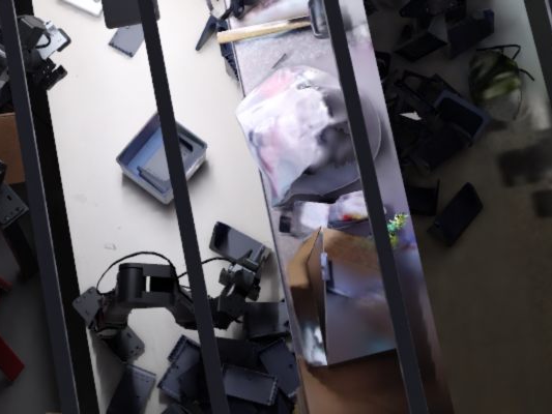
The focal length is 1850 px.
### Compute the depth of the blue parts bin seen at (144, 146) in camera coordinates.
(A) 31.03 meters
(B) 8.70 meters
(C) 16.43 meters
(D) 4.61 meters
D

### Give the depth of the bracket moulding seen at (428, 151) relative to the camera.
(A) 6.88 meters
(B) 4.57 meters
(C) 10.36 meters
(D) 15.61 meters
B

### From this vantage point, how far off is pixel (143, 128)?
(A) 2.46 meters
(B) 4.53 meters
B

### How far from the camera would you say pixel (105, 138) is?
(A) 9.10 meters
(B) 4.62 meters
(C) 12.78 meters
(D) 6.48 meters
B

